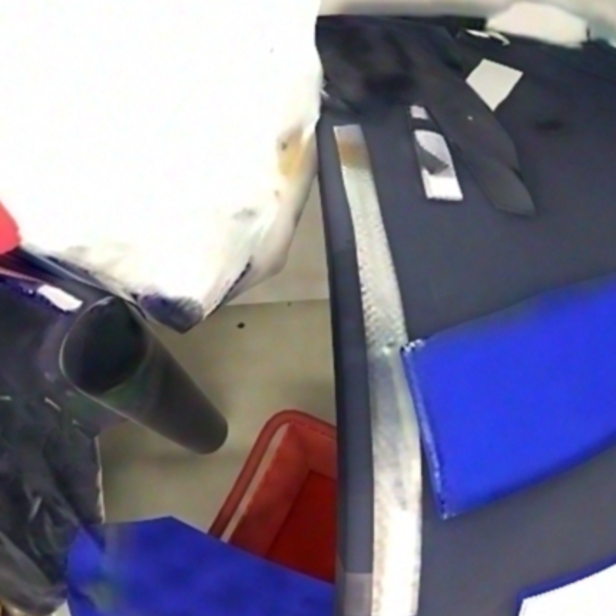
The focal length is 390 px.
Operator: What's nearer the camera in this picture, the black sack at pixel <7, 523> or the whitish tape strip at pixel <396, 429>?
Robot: The whitish tape strip.
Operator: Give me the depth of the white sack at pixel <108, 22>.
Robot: 19 centimeters.
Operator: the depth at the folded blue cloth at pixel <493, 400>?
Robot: 21 centimeters.
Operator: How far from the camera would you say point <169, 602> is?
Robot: 42 centimeters.
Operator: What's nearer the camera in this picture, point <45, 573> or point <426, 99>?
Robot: Point <426, 99>.
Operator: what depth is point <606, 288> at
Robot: 24 centimeters.
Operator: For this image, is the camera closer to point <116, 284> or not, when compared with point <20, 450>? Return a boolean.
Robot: True
